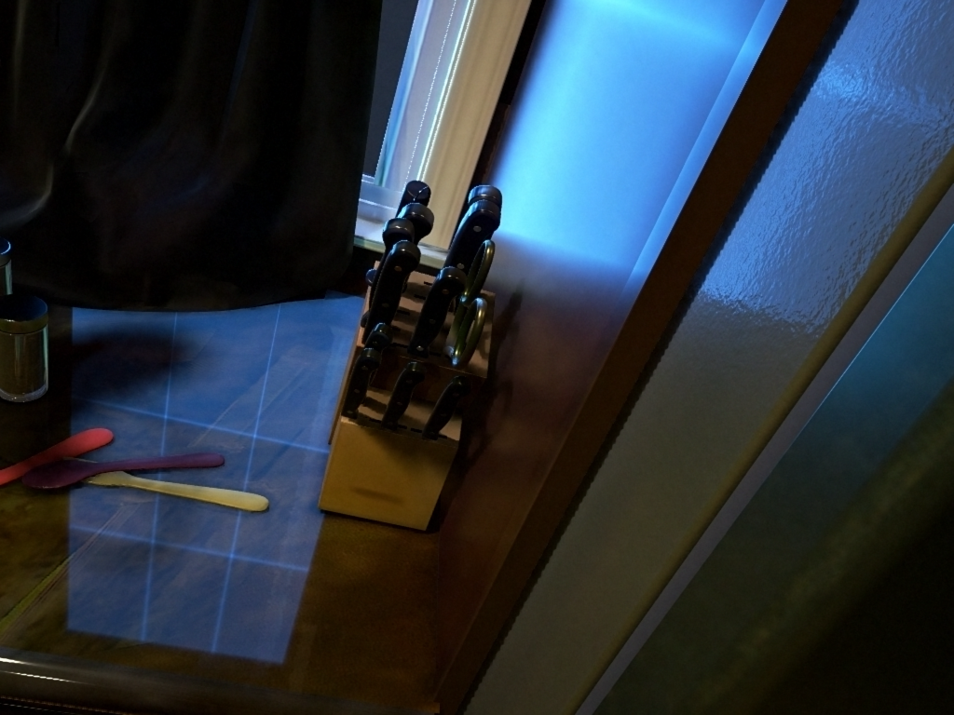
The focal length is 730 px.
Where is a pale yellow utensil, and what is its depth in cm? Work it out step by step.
Position in the image: (170, 489)
Opposite edges: (95, 475), (268, 505)
Apparent size = √((268 − 95)² + (505 − 475)²) = 176 px
True size ≈ 14.6 cm
Distance = focal length × true size ÷ apparent size = 730 × 14.6 ÷ 176 = 60.6 cm
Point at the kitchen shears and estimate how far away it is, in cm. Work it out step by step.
Position in the image: (480, 307)
Opposite edges: (453, 367), (494, 245)
Apparent size = √((494 − 453)² + (367 − 245)²) = 129 px
True size ≈ 9.4 cm
Distance = focal length × true size ÷ apparent size = 730 × 9.4 ÷ 129 = 53.2 cm
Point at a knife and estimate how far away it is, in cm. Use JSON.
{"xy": [448, 406], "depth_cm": 56.9}
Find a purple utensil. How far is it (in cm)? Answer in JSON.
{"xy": [65, 469], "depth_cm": 61.3}
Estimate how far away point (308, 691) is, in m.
0.535
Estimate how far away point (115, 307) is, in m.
0.812
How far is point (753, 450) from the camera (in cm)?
28.7
